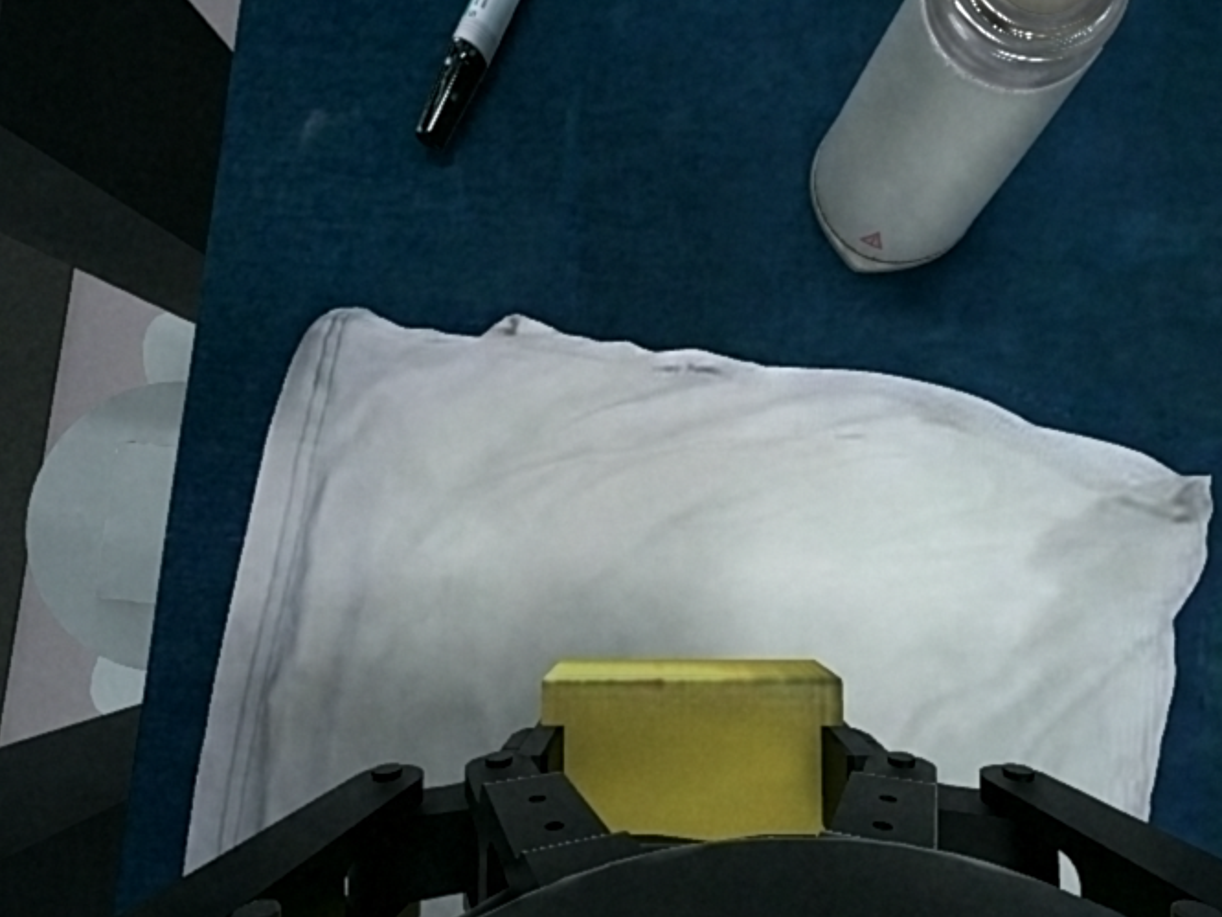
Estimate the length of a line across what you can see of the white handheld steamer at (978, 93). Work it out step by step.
True span ~ 5.8 cm
Opposite edges: (885, 34), (1039, 132)
Apparent span = sqrt((1039 - 885)**2 + (132 - 34)**2) = 183 px
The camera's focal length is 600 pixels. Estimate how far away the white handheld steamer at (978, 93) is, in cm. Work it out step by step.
Depth = focal length * true span / apparent span = 600 * 5.8 / 183 = 19.0 cm
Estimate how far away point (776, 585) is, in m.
0.254
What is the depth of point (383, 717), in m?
0.250
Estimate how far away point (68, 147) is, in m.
0.308
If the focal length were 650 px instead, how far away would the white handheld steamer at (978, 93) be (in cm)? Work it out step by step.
Depth = focal length * true span / apparent span = 650 * 5.8 / 183 = 20.6 cm
